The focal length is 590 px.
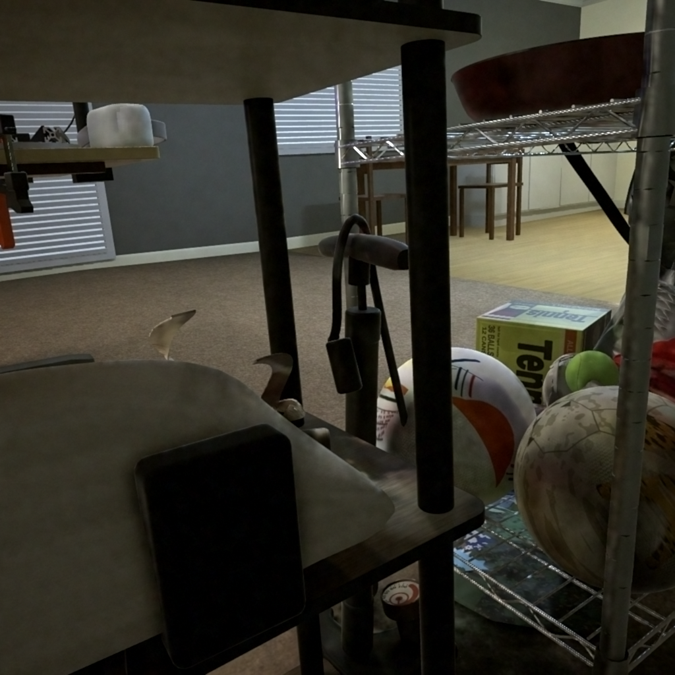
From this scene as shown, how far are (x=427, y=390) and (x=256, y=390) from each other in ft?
4.524

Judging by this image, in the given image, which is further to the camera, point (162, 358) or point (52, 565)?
point (162, 358)

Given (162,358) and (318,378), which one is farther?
(162,358)

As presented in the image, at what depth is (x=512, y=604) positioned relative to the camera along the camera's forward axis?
0.857 m

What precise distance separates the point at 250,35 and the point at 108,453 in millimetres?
246

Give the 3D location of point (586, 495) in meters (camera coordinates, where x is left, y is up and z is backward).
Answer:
(-0.225, -0.143, -0.534)

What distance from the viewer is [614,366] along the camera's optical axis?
764mm

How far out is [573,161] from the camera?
1032 mm

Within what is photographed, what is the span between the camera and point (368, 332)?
0.640m

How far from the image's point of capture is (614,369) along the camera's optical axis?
762mm

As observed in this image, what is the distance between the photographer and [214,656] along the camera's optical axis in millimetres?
336

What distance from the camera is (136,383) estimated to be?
350 millimetres

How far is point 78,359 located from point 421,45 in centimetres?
195.1

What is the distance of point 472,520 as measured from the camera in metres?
0.450

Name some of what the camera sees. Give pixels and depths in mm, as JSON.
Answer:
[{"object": "black rectangular slab", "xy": [227, 566], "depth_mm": 320}, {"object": "bicycle pump", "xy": [362, 325], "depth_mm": 638}]

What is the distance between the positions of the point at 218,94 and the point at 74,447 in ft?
1.145

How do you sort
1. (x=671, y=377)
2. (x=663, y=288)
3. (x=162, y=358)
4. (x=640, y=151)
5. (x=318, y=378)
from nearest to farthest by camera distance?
(x=640, y=151), (x=671, y=377), (x=663, y=288), (x=318, y=378), (x=162, y=358)

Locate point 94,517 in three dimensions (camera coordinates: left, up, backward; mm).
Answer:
(125, -93, -304)
